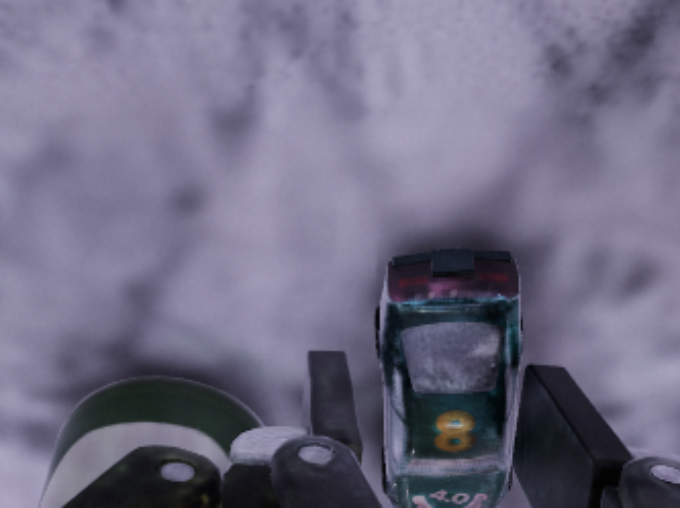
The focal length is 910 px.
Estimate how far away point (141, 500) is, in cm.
10.8
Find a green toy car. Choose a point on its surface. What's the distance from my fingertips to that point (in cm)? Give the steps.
Where the fingertips would meet: pixel (429, 404), depth ~ 16.9 cm
Green toy car: pixel (440, 313), depth ~ 16.1 cm
Ahead = object depth - fingertip depth = 16.1 - 16.9 = -0.8 cm
Right of the fingertips ~ 0.1 cm
Down from the fingertips ~ -1.8 cm
Total distance = sqrt(ahead**2 + right**2 + down**2) = sqrt((-0.8)**2 + 0.1**2 + (-1.8)**2) = 2.0 cm
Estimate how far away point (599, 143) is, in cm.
15.3
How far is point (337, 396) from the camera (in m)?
0.144
